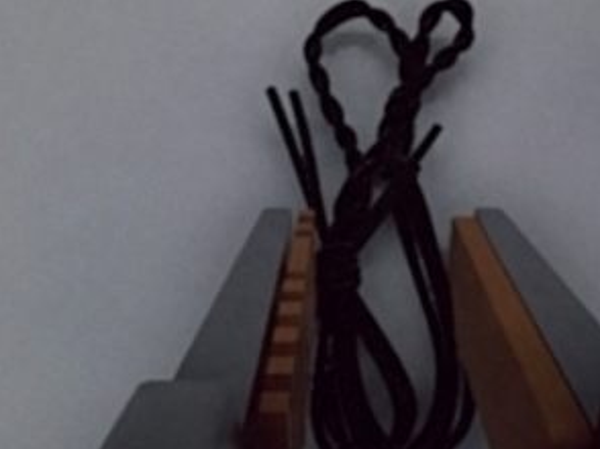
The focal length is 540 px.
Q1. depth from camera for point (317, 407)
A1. 7.3 cm

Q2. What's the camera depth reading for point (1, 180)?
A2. 9.0 cm

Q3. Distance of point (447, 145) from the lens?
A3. 8.4 cm

